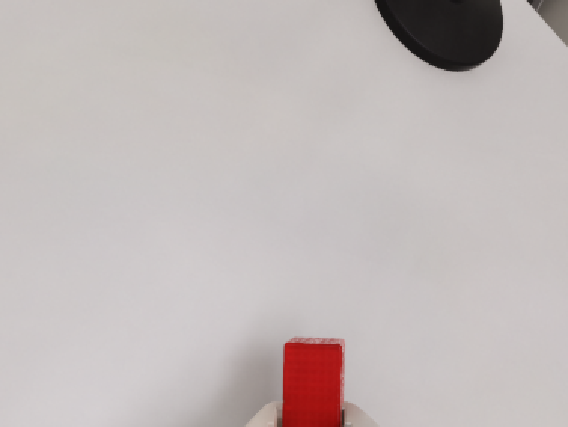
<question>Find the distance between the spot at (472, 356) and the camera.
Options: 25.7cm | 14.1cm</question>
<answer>25.7cm</answer>
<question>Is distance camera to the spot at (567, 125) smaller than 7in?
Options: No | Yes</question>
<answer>No</answer>
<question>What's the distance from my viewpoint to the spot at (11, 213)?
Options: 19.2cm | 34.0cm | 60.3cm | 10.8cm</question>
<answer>19.2cm</answer>
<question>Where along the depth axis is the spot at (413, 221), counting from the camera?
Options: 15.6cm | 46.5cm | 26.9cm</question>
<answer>26.9cm</answer>
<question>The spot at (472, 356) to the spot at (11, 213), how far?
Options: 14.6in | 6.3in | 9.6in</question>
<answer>9.6in</answer>
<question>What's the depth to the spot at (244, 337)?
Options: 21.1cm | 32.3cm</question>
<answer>21.1cm</answer>
